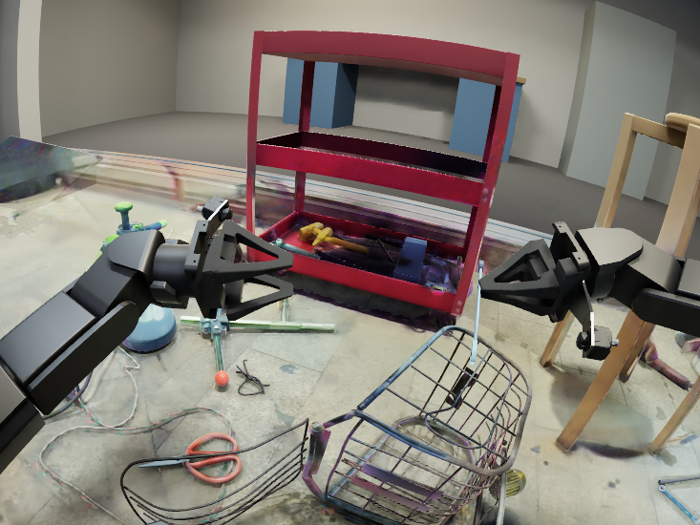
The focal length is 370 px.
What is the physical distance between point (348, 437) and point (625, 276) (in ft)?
1.22

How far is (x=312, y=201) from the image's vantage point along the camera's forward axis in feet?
5.01

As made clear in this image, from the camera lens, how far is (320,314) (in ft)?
3.40

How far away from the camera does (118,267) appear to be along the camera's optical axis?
33.7cm

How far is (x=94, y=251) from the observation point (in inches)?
47.32

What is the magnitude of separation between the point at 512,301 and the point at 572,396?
0.66 metres

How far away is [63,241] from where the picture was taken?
124.5 centimetres

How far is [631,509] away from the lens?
0.49 meters

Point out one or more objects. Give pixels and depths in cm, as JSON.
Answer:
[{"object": "wire basket", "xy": [504, 475], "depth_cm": 44.1}, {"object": "red tool cart", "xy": [291, 156], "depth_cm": 93.4}, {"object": "red handled scissors", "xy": [200, 476], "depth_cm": 53.3}]

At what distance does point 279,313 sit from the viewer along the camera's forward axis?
101.9cm

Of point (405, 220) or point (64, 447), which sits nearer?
point (64, 447)

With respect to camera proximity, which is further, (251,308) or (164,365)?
(164,365)

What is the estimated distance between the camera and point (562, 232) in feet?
1.10

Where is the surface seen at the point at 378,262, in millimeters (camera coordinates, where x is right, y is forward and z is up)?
(86, 1126, -1)

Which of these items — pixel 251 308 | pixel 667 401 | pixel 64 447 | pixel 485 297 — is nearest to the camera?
pixel 485 297

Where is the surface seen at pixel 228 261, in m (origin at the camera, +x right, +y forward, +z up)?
(-0.114, 0.338, 0.002)

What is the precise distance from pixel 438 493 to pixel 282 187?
1420 mm

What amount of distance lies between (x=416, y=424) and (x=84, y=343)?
63.5 cm
